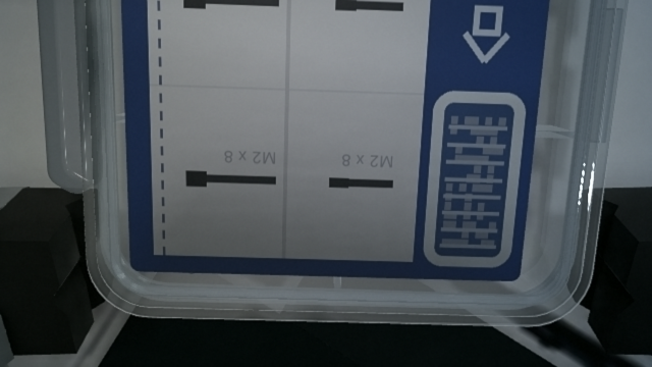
Measure the straight-line distance from pixel (462, 342) to pixel (618, 102). Report lengths in inches. 2.0
I want to know how far pixel (618, 102) is from the camera. Report lengths in inches. 3.9
Need depth of pixel (462, 342) from the camera. Report lengths in inches. 4.2
Kindly provide the distance between pixel (395, 343) and pixel (247, 366). Report lengths in inches. 1.1
i need the depth for pixel (395, 343)
Report lengths in inches. 4.2
Tell me the distance between the camera and pixel (99, 325). Report lengths in inches. 4.2
Please tell me the depth of pixel (400, 354) as seen from the camera. Report lengths in inches. 4.2
